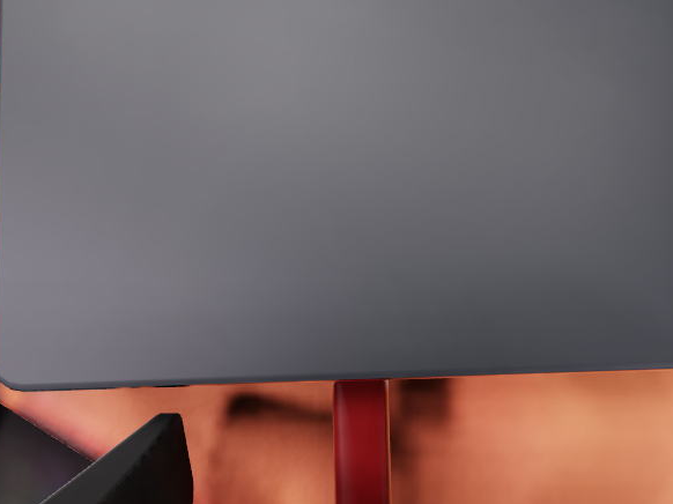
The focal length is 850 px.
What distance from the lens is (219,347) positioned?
0.10 m

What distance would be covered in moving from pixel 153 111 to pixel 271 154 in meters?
0.01

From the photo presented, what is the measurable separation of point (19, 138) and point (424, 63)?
0.155 feet

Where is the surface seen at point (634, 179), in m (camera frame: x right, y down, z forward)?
(0.034, -0.008, 0.093)

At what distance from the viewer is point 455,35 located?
0.10 meters

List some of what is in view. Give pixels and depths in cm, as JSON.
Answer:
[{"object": "small red usb stick", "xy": [364, 472], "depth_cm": 10.5}]

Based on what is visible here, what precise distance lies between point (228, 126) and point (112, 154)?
0.044 ft

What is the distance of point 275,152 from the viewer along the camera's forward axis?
9.7cm

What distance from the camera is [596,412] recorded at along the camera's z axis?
122mm

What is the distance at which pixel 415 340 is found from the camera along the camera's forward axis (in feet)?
0.31

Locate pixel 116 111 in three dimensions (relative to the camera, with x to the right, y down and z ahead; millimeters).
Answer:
(-25, -16, 99)

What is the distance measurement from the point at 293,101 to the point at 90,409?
0.193 feet

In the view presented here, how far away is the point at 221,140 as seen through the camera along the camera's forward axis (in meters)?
0.10

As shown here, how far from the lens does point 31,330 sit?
0.324ft

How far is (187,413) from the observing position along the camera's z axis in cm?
12.7
